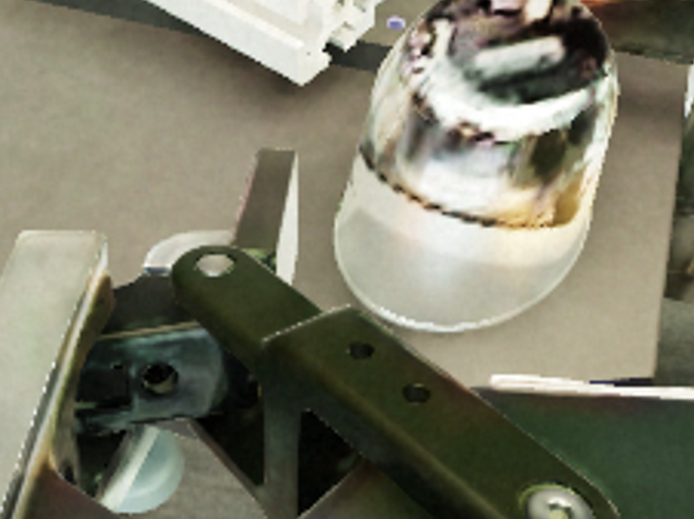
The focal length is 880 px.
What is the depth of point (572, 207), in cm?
22.9
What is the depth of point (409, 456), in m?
0.083
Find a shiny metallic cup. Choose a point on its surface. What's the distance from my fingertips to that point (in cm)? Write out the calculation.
Where the fingertips would meet: at (527, 178), depth ≈ 16.9 cm
Shiny metallic cup: at (526, 130), depth ≈ 20.5 cm
Forward = object depth − fingertip depth = 20.5 − 16.9 = 3.6 cm
Right of the fingertips ≈ 0.8 cm
Down from the fingertips ≈ -1.6 cm
Straight-line distance = √(forward² + right² + down²) = √(3.6² + 0.8² + (-1.6)²) = 4.0 cm
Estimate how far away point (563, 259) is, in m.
0.246
